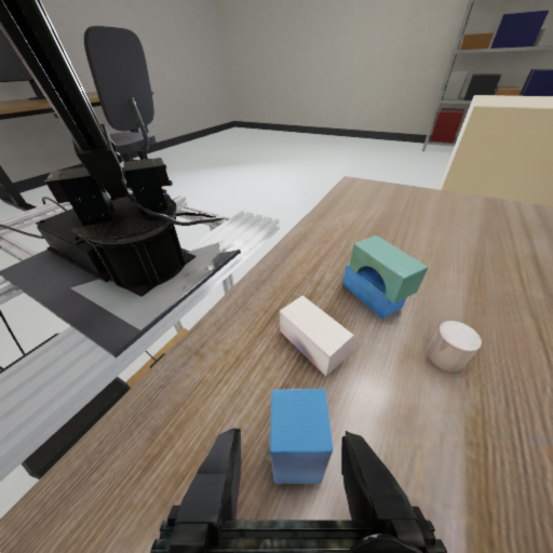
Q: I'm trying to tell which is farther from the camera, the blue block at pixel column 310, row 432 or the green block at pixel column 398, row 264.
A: green block
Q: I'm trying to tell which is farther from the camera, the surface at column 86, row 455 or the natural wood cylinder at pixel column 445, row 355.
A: natural wood cylinder at pixel column 445, row 355
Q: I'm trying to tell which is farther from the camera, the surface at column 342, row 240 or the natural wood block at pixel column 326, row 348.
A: surface at column 342, row 240
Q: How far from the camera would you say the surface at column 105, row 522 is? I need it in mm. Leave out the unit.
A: 146
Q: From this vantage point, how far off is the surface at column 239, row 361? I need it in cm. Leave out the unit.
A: 22.2
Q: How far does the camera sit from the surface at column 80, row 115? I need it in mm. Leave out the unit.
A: 174
